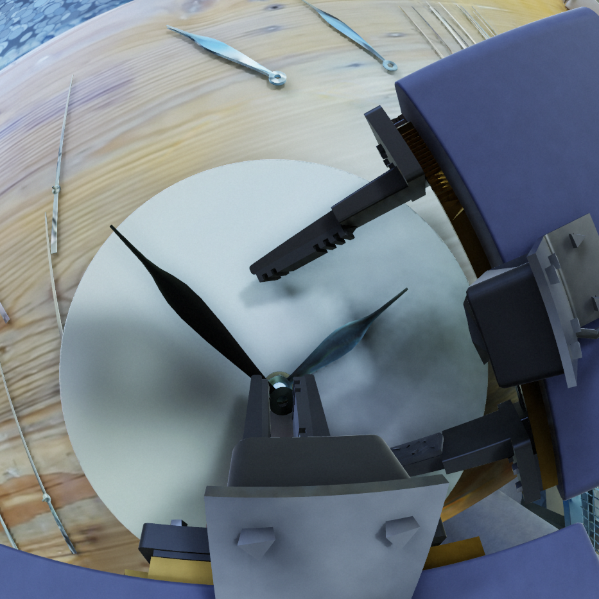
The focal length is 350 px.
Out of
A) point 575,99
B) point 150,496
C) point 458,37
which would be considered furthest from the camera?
point 458,37

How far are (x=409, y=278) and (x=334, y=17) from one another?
7.94 inches

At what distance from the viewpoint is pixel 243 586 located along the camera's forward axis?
32mm

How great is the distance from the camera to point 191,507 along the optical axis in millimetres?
132

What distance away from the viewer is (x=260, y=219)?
0.494ft

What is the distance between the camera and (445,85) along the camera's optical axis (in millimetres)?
85

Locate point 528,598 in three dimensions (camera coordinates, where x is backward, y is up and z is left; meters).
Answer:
(-0.041, -0.056, -0.048)

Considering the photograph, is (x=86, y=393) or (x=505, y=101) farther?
(x=86, y=393)

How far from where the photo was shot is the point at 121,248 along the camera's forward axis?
0.468 ft

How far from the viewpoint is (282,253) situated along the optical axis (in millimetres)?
125

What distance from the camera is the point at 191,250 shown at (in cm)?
14.6

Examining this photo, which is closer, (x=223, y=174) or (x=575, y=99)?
(x=575, y=99)

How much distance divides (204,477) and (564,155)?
0.176 metres

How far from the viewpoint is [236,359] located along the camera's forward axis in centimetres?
12.5

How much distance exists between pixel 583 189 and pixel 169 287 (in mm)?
140

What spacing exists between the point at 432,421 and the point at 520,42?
15.3 centimetres

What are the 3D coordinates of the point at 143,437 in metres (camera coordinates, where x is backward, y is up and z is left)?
(-0.134, -0.059, 0.067)
